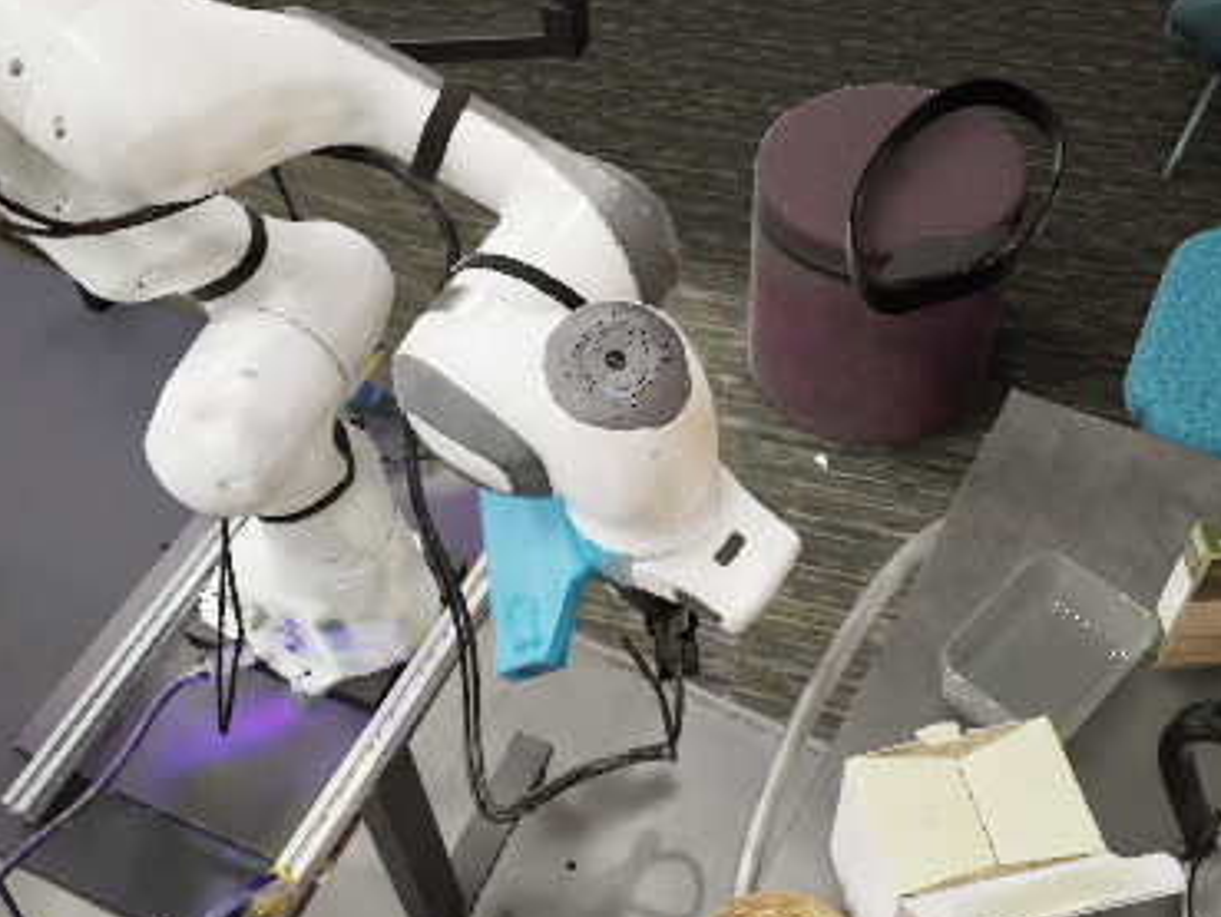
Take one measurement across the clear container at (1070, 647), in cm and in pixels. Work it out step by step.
Actual span ≈ 13.1 cm
Edge pixels: (986, 602), (1099, 701)
Span in the image = √((1099 - 986)² + (701 - 602)²) = 150 px
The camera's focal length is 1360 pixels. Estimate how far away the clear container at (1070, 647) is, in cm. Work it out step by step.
Depth = focal length × actual span / span in the image = 1360 × 13.1 / 150 = 118.8 cm
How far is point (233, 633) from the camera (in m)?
1.247
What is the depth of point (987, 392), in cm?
262.1
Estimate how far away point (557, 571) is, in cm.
78.5
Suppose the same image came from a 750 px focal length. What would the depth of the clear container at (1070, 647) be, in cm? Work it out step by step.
Depth = focal length × actual span / span in the image = 750 × 13.1 / 150 = 65.5 cm
